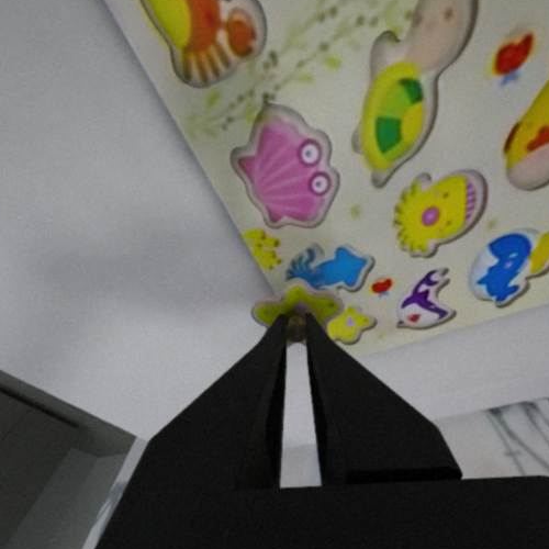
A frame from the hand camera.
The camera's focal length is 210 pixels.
Is point (77, 212) more in the foreground than point (427, 35)? (yes/no)
no
Measure the straight-line distance from point (283, 255) to point (350, 175). A rough figure will do.
6 centimeters
If I drew a straight line from point (433, 26) to point (180, 123), how long would it be? A rough figure will do.
12 centimeters
Which is more close to camera, point (350, 175) or point (101, 387)?
point (350, 175)
Is point (180, 123) less than 5 centimeters away from where the picture was taken? (yes/no)
no
What's the distance from my viewpoint to point (433, 26)? A rough figure will do.
8 centimeters
How far into the scene is point (283, 255), counting from the camera? A rough figure will do.
15 centimeters
How distant is point (77, 212) from point (427, 35)? A rough figure will do.
21 centimeters
